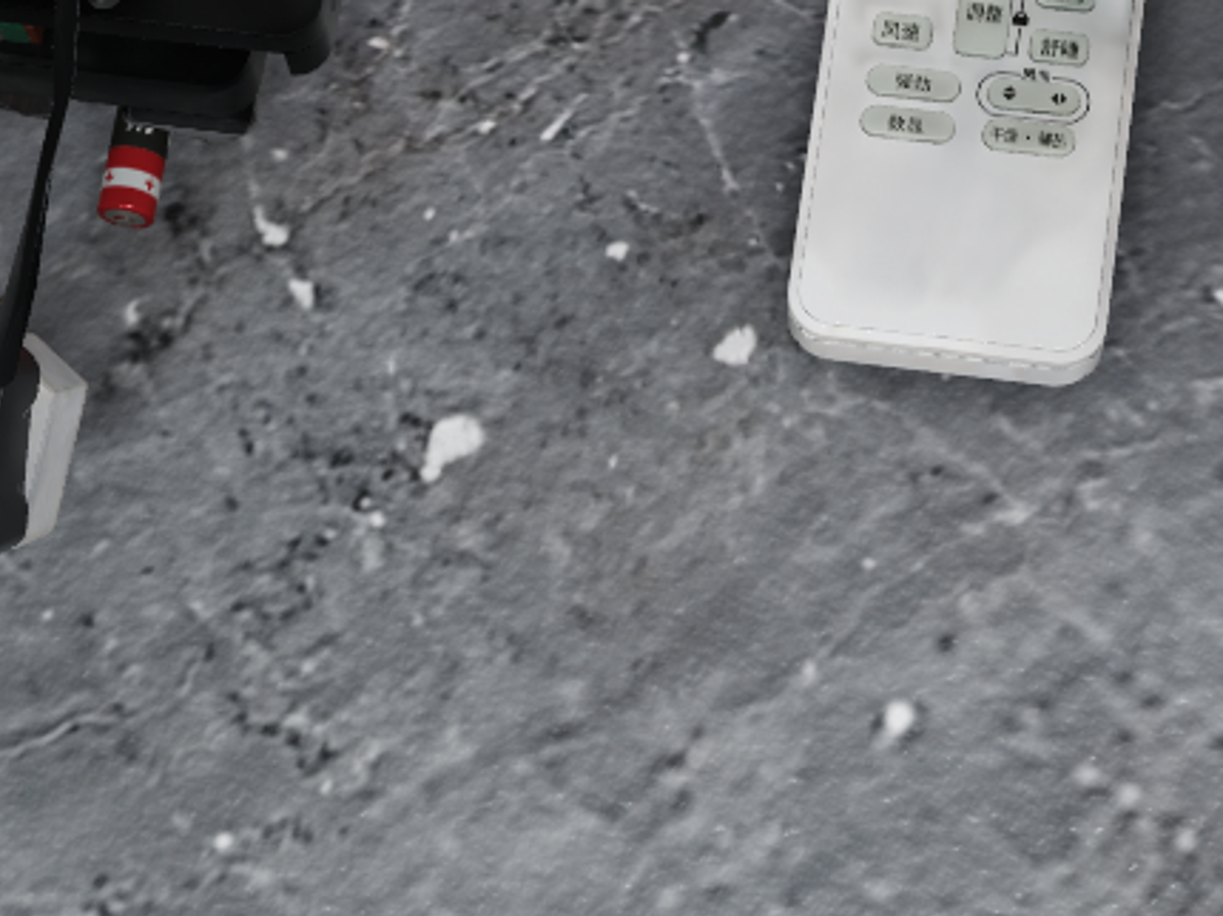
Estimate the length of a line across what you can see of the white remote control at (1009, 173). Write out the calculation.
Real size: about 5.4 cm
Endpoints: (808, 150), (1123, 187)
Size in the image = sqrt((1123 - 808)^2 + (187 - 150)^2) = 317 px
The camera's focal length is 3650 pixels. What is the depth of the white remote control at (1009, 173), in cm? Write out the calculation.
Depth = focal length * real size / size in the image = 3650 * 5.4 / 317 = 62.2 cm
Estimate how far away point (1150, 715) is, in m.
0.608
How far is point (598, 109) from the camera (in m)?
0.647
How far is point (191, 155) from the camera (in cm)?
64.8
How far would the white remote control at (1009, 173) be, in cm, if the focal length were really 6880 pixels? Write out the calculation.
Depth = focal length * real size / size in the image = 6880 * 5.4 / 317 = 117.2 cm
